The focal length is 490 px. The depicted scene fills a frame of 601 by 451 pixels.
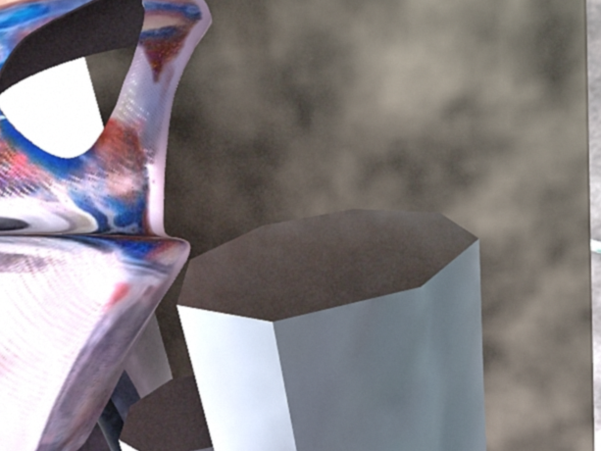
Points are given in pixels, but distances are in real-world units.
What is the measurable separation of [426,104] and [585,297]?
0.140 m

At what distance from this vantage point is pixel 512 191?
0.260 m

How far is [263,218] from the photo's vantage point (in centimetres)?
28.6

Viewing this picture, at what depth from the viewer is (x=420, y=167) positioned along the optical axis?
0.264 metres

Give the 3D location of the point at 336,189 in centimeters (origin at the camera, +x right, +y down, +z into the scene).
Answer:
(2.0, -2.0, 27.5)

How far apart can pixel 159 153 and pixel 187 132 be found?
7.2cm

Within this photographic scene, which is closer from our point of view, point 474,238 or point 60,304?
point 474,238

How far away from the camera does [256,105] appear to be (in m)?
0.269

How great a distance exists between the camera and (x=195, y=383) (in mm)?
71

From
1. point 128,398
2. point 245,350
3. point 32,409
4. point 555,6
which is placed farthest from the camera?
point 128,398

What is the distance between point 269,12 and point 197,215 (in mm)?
118

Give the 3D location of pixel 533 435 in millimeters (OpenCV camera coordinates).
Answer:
(144, 130, 296)

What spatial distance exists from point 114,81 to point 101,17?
4.2 cm

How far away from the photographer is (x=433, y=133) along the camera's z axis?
0.848 ft

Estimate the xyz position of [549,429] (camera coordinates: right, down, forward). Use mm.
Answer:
(152, 125, 293)

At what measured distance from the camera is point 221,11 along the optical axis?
0.851 feet

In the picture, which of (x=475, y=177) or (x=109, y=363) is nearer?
(x=109, y=363)

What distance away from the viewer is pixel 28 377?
190mm

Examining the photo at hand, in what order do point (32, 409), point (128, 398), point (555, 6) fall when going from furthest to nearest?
point (128, 398) → point (555, 6) → point (32, 409)

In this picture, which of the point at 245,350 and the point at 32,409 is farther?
the point at 32,409

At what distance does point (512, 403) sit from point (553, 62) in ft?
0.643

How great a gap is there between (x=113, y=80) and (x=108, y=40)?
0.028 metres

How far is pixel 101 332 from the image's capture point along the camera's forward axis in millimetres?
194
